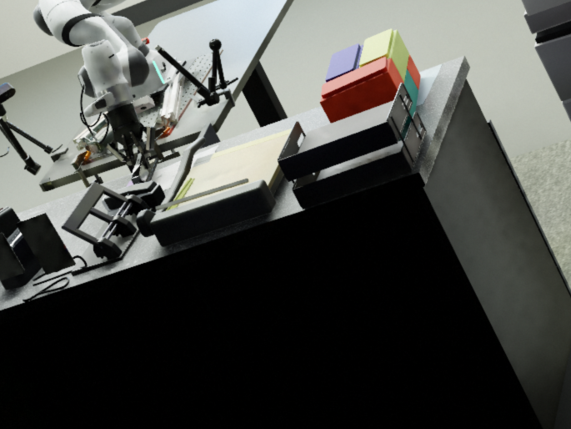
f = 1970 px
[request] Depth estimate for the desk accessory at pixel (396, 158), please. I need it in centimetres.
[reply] It's 431 cm away.
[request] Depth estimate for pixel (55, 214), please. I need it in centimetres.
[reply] It's 522 cm away.
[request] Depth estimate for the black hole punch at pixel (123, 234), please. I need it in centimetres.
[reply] It's 477 cm away.
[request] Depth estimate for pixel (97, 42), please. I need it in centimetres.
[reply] It's 506 cm away.
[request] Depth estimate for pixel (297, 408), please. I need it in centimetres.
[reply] It's 470 cm away.
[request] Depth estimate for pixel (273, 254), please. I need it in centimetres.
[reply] It's 450 cm away.
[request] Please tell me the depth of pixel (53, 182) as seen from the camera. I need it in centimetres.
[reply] It's roughly 574 cm from the lens.
